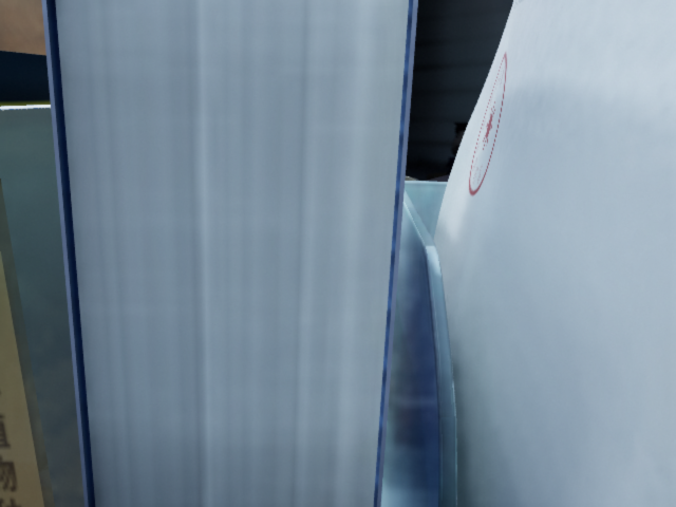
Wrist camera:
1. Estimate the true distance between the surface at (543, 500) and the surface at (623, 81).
68 millimeters
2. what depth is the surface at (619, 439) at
79 millimeters
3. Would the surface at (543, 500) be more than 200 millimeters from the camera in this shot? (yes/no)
no
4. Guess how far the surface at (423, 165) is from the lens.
567 millimeters
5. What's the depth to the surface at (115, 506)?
35 millimeters
